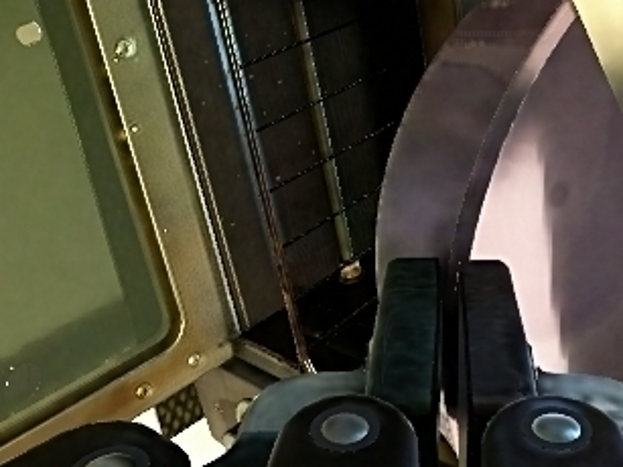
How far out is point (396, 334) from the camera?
92 mm

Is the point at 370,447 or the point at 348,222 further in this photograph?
the point at 348,222

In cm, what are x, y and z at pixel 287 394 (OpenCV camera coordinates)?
(-0.2, 1.6, 8.8)

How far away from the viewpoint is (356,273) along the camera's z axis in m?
0.49

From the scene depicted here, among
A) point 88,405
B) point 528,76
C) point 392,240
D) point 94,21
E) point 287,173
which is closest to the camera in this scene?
point 528,76

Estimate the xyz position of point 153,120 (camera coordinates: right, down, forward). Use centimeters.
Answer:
(-7.2, -5.2, 40.7)

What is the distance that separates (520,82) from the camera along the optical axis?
10.3cm

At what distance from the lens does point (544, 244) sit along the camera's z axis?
169 millimetres

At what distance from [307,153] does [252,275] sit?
0.07m

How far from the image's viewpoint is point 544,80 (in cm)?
15.6

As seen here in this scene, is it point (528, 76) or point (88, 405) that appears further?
point (88, 405)

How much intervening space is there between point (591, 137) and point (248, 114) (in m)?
0.20

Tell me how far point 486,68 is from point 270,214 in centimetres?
25.0

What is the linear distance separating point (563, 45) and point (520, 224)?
0.116 ft

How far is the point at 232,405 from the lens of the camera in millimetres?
479

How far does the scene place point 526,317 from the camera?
0.17 metres

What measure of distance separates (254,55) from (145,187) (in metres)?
0.09

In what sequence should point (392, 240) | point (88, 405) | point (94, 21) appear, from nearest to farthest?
point (392, 240), point (94, 21), point (88, 405)

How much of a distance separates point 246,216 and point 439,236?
340mm

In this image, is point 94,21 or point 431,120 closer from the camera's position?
point 431,120

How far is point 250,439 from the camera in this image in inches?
3.24

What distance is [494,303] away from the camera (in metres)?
0.10

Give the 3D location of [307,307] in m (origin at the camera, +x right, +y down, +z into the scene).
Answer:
(-0.002, 0.041, 0.480)
